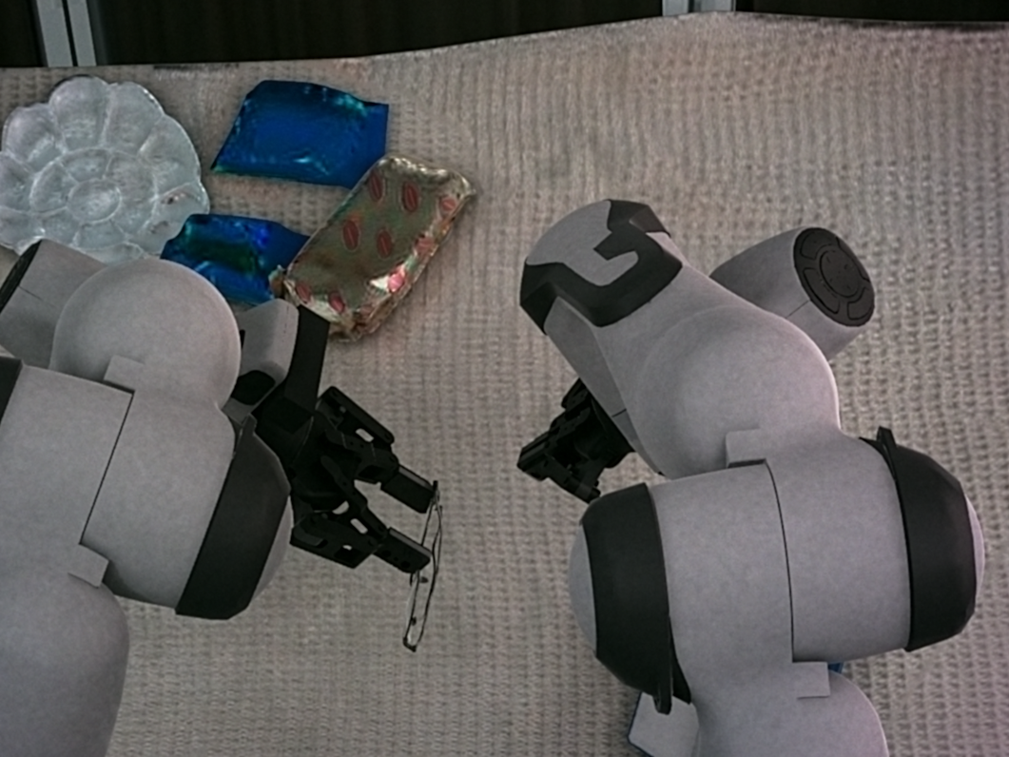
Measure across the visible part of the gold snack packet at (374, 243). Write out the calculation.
Real span ≈ 7.9 cm
Opposite edges: (337, 207), (414, 282)
Apparent span = √((414 − 337)² + (282 − 207)²) = 107 px
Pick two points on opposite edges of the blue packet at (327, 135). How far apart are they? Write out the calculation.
Real span ≈ 11.6 cm
Opposite edges: (233, 124), (385, 143)
Apparent span = √((385 − 233)² + (143 − 124)²) = 153 px
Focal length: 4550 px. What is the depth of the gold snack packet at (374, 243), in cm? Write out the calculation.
Distance from the camera = focal length × real span ÷ apparent span = 4550 × 7.9 ÷ 107 = 335.9 cm
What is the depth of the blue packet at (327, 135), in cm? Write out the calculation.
Distance from the camera = focal length × real span ÷ apparent span = 4550 × 11.6 ÷ 153 = 345.0 cm
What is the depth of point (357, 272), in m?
3.308
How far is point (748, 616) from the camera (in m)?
2.367
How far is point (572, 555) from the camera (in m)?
2.405
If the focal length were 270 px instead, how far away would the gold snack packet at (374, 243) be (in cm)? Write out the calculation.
Distance from the camera = focal length × real span ÷ apparent span = 270 × 7.9 ÷ 107 = 19.9 cm
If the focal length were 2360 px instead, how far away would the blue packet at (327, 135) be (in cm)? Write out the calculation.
Distance from the camera = focal length × real span ÷ apparent span = 2360 × 11.6 ÷ 153 = 178.9 cm
